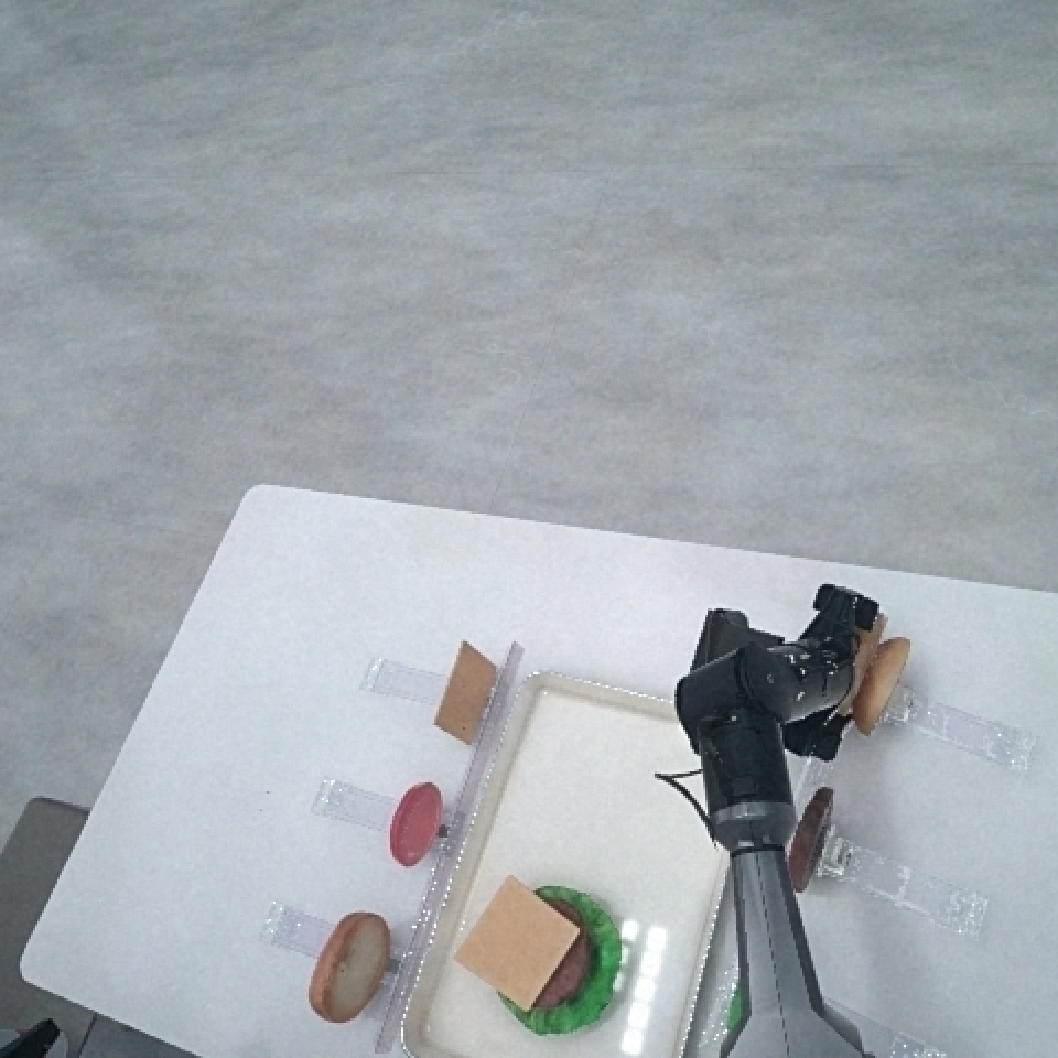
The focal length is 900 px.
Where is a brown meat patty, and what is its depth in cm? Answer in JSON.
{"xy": [574, 962], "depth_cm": 76.3}
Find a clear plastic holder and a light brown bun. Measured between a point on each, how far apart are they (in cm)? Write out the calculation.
Clear plastic holder: pixel (854, 869), depth ≈ 78.2 cm
Light brown bun: pixel (871, 708), depth ≈ 76.1 cm
Offset across the image ≈ 14.5 cm
Depth offset = 78.2 - 76.1 = 2.1 cm
Straight-line distance = sqrt(offset across the image^2 + depth offset^2) = sqrt(14.5^2 + 2.1^2) = 14.7 cm
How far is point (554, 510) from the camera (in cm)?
194.2
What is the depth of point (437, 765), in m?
0.933
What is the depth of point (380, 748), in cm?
96.0
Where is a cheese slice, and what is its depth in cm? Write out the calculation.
Pixel: (514, 937)
Opposite edges: (490, 984), (545, 901)
Span in pixels = sqrt((545 - 490)^2 + (984 - 901)^2) = 100 px
Physical span ≈ 8.2 cm
Distance = focal length * physical span / span in pixels = 900 * 8.2 / 100 = 73.8 cm
